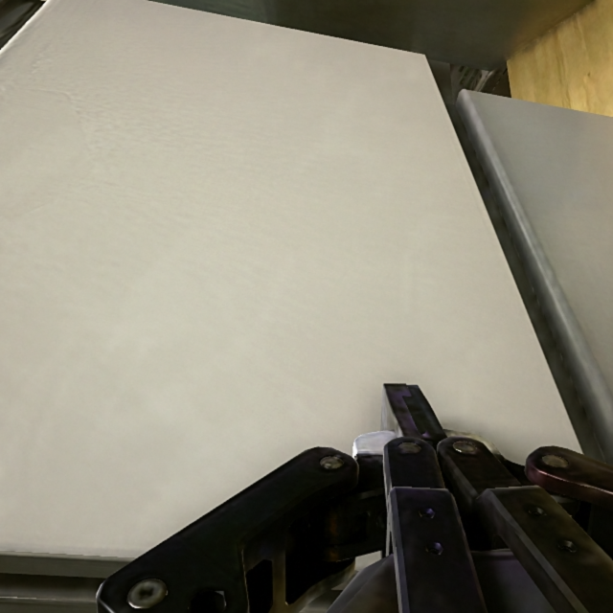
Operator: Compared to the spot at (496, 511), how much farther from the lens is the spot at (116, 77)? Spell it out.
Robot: eight inches
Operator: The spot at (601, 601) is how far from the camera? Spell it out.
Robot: three inches
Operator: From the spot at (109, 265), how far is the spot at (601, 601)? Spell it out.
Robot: seven inches
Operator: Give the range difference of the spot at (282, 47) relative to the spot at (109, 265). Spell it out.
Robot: seven inches
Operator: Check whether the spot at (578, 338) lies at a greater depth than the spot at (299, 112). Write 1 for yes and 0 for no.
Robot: 0
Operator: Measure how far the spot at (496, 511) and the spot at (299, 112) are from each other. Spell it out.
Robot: ten inches
